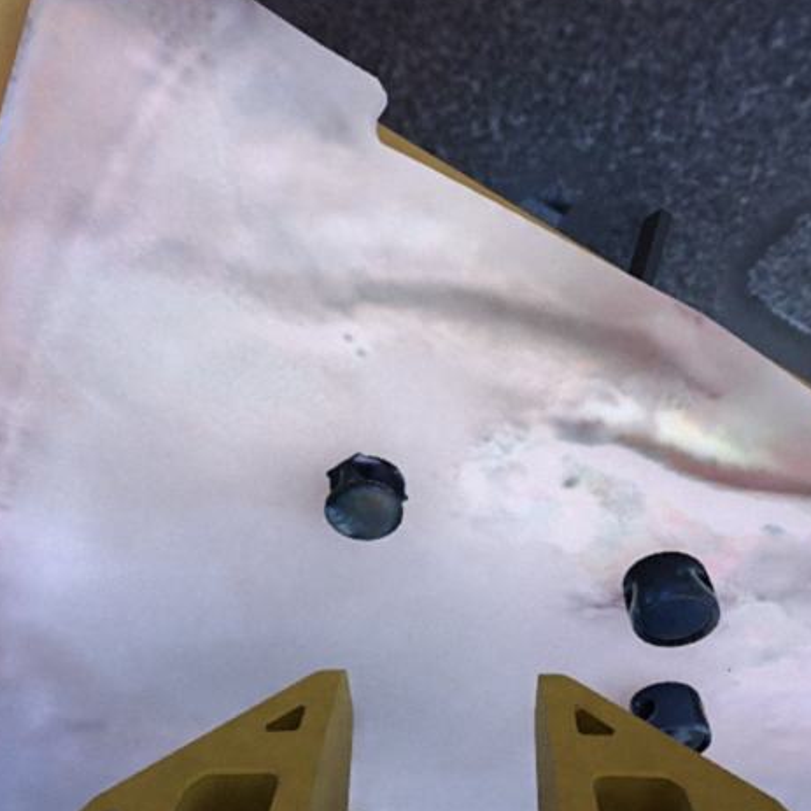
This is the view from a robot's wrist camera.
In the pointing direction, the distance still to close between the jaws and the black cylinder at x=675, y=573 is 2.4 cm.
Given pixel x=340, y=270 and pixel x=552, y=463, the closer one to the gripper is pixel x=552, y=463.
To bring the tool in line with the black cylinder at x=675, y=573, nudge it right.
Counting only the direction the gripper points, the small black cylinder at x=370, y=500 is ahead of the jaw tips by 2.1 cm.
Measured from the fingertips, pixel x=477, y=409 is 4.5 cm away.
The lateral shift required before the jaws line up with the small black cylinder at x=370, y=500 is 1.2 cm left.
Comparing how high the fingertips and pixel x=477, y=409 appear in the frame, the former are lower.
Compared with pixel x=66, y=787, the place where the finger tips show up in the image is higher.
